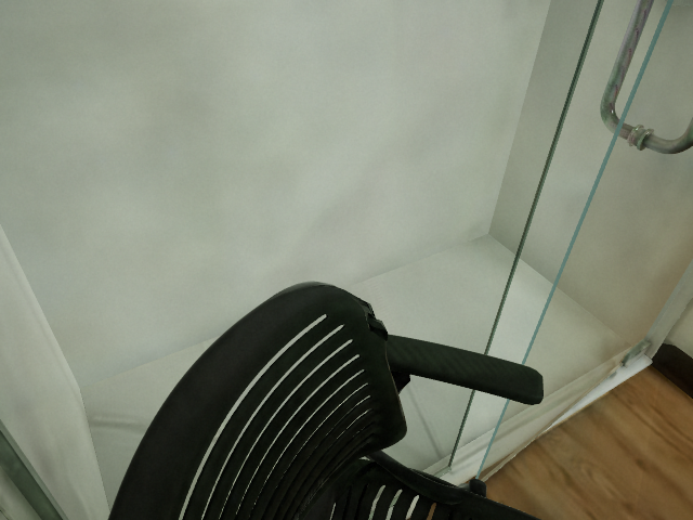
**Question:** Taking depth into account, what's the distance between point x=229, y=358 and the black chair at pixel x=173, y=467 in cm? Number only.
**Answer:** 10

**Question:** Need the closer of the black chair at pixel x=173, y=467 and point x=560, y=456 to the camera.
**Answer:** black chair at pixel x=173, y=467

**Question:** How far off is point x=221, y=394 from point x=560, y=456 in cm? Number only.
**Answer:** 121

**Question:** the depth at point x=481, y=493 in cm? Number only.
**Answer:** 77

